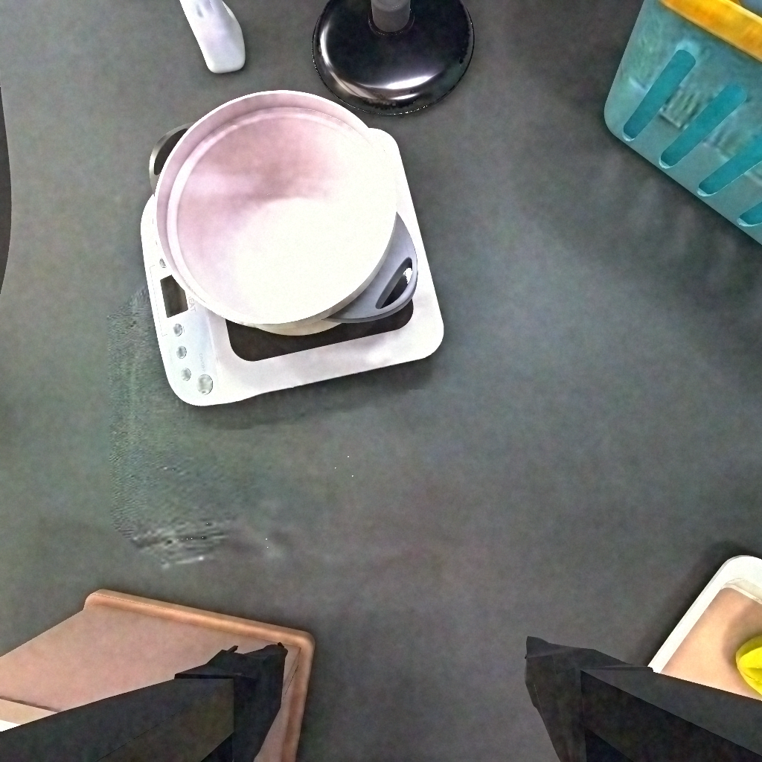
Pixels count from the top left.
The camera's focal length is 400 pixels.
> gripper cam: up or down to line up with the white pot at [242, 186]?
up
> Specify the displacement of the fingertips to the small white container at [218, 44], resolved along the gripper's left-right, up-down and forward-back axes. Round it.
left 12 centimeters, up 32 centimeters and forward 15 centimeters
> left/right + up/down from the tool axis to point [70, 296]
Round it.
left 23 centimeters and up 14 centimeters
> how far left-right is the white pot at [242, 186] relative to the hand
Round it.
left 9 centimeters
